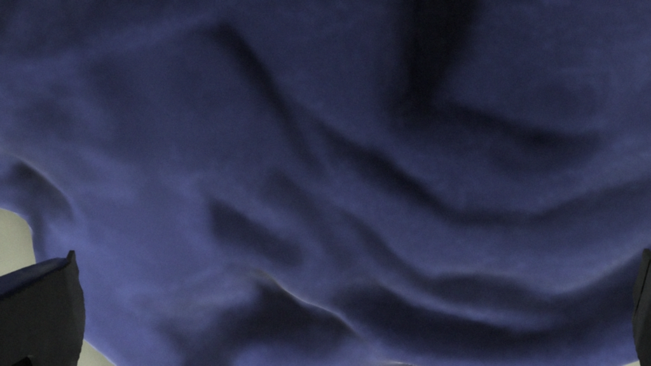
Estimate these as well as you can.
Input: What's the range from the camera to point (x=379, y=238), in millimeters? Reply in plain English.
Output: Looking through the camera, point (x=379, y=238) is about 147 millimeters away.
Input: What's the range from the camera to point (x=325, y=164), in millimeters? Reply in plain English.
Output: Point (x=325, y=164) lies at roughly 135 millimeters from the camera.
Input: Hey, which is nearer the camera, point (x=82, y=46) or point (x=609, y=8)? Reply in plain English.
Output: Depth-wise, of point (x=82, y=46) and point (x=609, y=8), the nearer is point (x=609, y=8).
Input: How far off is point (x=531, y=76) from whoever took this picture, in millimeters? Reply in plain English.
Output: Looking through the camera, point (x=531, y=76) is about 108 millimeters away.
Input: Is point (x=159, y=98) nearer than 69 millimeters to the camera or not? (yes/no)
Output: no
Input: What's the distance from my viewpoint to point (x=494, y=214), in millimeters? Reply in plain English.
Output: From the lens, point (x=494, y=214) is about 132 millimeters away.
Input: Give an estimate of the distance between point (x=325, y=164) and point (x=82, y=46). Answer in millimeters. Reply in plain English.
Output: From point (x=325, y=164) to point (x=82, y=46) it is 49 millimeters.
